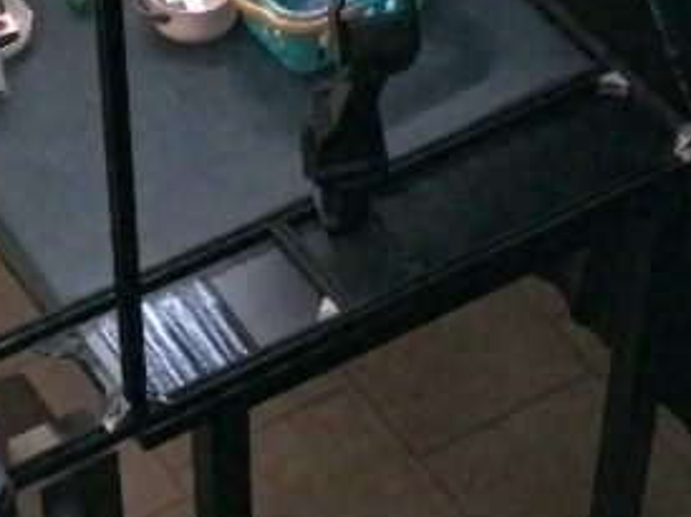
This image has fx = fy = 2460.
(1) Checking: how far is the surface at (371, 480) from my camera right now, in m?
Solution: About 3.50 m from the camera.
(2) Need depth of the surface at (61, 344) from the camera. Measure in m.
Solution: 2.66 m, roughly.
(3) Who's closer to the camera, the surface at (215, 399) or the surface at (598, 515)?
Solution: The surface at (215, 399), I think.
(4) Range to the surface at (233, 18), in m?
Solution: Maybe 3.00 m.
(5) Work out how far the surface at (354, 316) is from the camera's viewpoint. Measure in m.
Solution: The depth is 2.67 m.
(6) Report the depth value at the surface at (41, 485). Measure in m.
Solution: 2.74 m, roughly.
